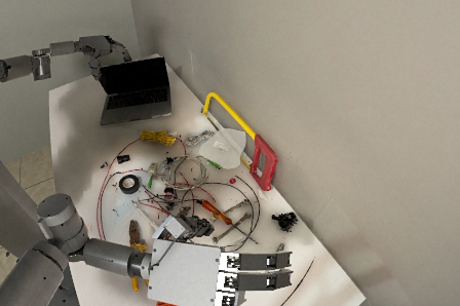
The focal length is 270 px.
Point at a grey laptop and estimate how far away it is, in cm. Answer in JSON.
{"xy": [131, 84], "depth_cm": 116.4}
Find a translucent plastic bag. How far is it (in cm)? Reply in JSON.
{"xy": [229, 156], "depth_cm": 88.9}
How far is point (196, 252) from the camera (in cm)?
35.0
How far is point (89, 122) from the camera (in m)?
1.080
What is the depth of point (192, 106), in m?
1.116
